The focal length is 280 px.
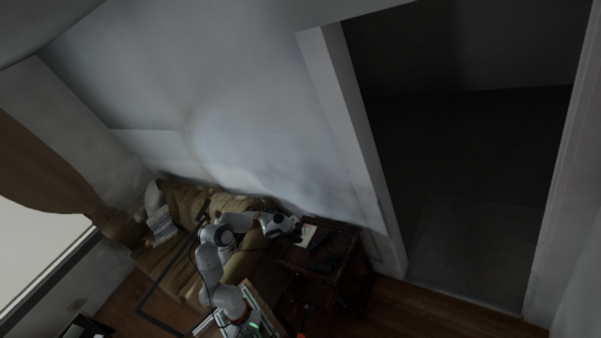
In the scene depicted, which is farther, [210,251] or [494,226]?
[494,226]

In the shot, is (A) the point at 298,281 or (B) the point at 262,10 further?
(A) the point at 298,281

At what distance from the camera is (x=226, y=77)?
1.558m

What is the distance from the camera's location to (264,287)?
7.640ft

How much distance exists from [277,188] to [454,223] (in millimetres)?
1570

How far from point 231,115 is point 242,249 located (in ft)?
3.389

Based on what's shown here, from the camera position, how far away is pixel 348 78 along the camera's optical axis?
49.52 inches

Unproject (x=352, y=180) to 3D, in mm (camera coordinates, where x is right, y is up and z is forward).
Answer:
(305, -69, 1640)

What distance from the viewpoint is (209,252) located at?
138.7 centimetres

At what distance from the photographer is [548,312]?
1585 millimetres

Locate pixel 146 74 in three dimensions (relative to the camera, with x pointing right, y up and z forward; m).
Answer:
(-1.088, 0.669, 1.984)

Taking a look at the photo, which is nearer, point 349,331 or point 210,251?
point 210,251

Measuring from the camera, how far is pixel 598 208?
3.310ft

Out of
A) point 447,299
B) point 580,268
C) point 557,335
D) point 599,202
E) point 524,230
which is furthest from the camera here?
point 524,230

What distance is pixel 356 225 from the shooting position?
2015mm

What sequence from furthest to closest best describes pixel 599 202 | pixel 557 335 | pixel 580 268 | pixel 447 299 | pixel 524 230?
1. pixel 524 230
2. pixel 447 299
3. pixel 557 335
4. pixel 580 268
5. pixel 599 202

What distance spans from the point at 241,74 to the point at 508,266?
225.7cm

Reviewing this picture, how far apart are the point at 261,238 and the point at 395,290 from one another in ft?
3.743

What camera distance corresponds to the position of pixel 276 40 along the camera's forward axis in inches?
47.64

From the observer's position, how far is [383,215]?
1758 millimetres

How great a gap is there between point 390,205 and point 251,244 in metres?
1.094

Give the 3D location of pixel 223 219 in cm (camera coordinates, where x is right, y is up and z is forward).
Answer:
(-41.2, -26.7, 148.9)

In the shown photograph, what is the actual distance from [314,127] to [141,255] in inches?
101.99
